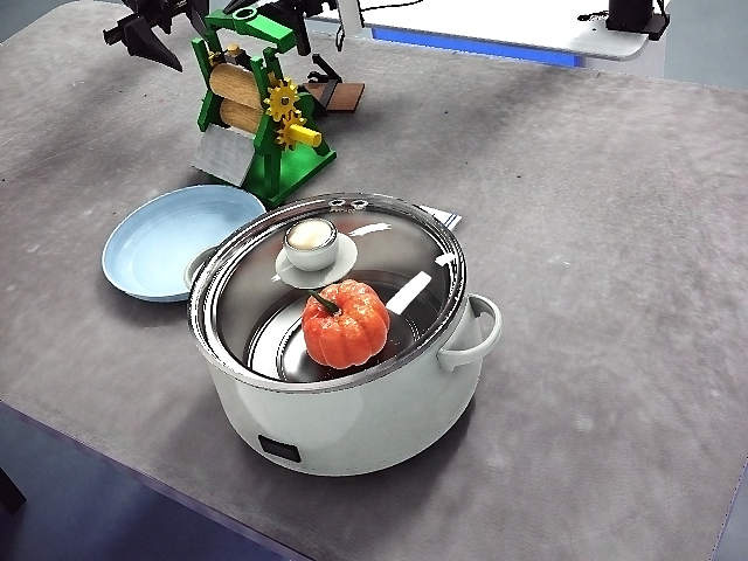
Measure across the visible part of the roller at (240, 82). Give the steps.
True span: about 3.9 cm
Endpoints: (234, 100), (245, 69)
Span in pixels = sqrt((245 - 234)^2 + (100 - 69)^2) = 33 px
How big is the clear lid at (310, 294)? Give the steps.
True span: about 23.4 cm
Endpoints: (188, 325), (460, 257)
Span in pixels = sqrt((460 - 188)^2 + (325 - 257)^2) = 280 px
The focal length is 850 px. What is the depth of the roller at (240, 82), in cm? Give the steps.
Depth = focal length * true span / span in pixels = 850 * 3.9 / 33 = 100.5 cm
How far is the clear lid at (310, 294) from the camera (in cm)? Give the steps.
Depth = focal length * true span / span in pixels = 850 * 23.4 / 280 = 71.0 cm
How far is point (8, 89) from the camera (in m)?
1.410
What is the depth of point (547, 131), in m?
1.071
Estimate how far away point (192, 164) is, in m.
1.065
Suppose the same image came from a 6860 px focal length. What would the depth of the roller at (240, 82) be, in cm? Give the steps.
Depth = focal length * true span / span in pixels = 6860 * 3.9 / 33 = 810.7 cm
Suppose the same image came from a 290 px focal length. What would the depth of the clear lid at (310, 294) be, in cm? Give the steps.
Depth = focal length * true span / span in pixels = 290 * 23.4 / 280 = 24.2 cm
